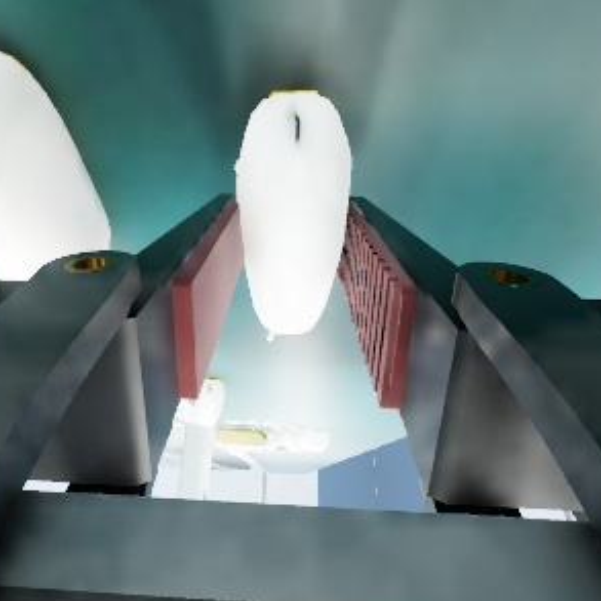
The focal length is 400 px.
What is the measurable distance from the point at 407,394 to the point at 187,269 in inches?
1.51

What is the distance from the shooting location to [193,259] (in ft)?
0.215

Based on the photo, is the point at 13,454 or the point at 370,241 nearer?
the point at 13,454

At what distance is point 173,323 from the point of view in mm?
59

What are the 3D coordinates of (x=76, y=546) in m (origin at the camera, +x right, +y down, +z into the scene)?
(-0.012, 0.012, 0.021)

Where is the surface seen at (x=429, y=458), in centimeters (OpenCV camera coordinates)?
(1.5, 1.9, 5.5)

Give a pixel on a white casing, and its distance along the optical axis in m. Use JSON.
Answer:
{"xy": [296, 173], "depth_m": 0.087}

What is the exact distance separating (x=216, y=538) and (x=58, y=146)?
119 mm

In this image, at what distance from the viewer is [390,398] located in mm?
67

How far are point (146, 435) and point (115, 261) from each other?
0.022 metres

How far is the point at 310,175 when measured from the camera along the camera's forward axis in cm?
8.8

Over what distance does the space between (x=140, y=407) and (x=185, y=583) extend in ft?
0.104

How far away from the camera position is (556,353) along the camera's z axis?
0.033m

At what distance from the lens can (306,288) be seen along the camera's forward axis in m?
0.108

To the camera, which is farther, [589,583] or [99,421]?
[99,421]

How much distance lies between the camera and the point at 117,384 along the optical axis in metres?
0.046

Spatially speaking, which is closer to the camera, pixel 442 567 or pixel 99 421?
pixel 442 567

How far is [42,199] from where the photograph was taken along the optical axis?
0.340 ft
